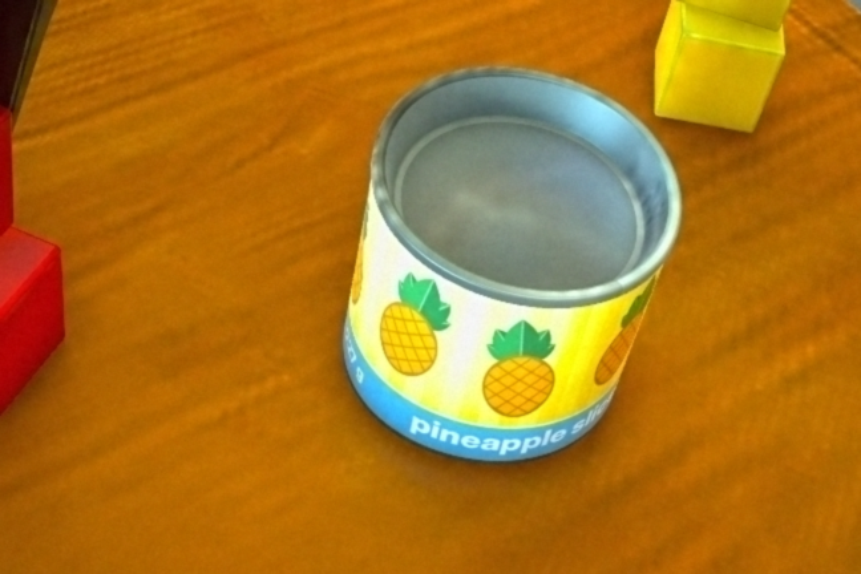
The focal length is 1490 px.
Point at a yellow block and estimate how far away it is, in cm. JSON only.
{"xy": [707, 59], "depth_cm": 40.2}
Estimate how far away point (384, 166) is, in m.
0.300
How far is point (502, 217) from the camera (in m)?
0.311
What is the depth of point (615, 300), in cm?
29.6
